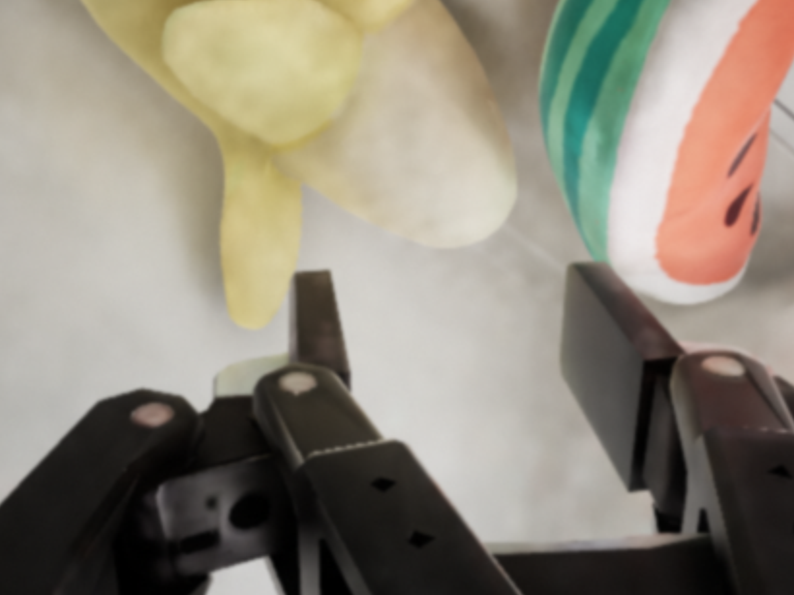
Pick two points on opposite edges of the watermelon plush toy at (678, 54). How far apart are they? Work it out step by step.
True span ≈ 4.4 cm
Edges: (553, 13), (780, 88)
Span in the image = √((780 - 553)² + (88 - 13)²) = 239 px
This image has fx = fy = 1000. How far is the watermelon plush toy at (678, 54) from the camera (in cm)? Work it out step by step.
Distance = focal length × true span / span in the image = 1000 × 4.4 / 239 = 18.4 cm
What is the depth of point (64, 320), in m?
0.23
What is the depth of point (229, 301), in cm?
23.6
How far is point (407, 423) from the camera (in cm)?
27.1
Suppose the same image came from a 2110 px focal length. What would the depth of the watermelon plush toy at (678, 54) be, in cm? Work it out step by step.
Distance = focal length × true span / span in the image = 2110 × 4.4 / 239 = 38.8 cm
